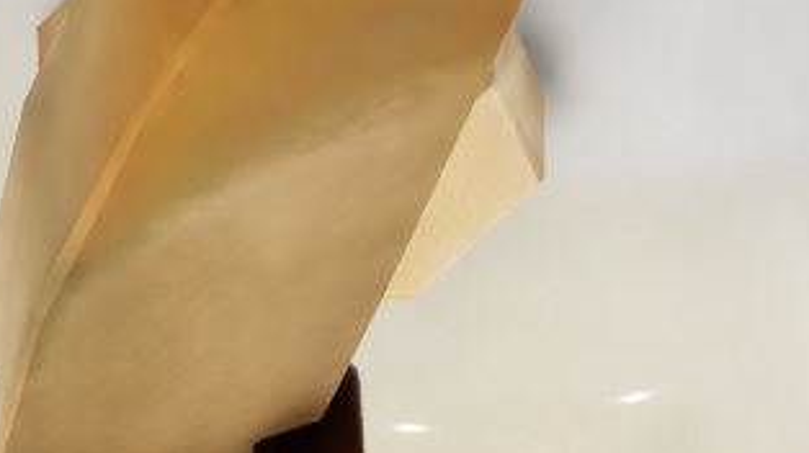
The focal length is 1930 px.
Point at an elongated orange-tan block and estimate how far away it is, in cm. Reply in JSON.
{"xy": [228, 93], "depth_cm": 9.1}
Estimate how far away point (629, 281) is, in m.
0.349
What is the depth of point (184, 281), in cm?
10.3
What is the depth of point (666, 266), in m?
0.345
